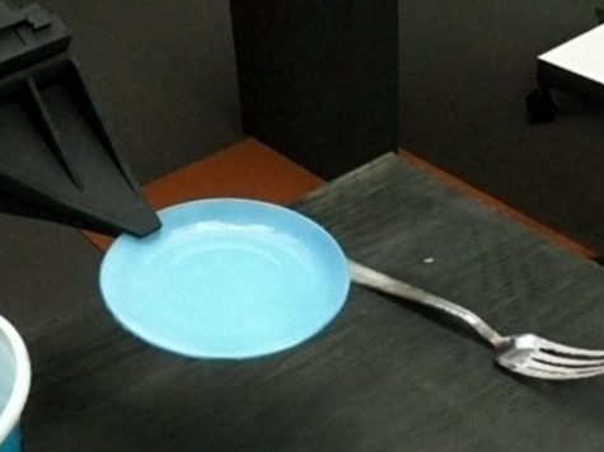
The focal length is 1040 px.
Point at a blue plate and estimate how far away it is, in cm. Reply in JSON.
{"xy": [193, 278], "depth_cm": 42.3}
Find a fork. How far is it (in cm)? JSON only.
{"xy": [507, 352], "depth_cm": 48.2}
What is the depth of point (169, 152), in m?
2.119
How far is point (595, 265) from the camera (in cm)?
52.9
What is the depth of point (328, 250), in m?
0.428
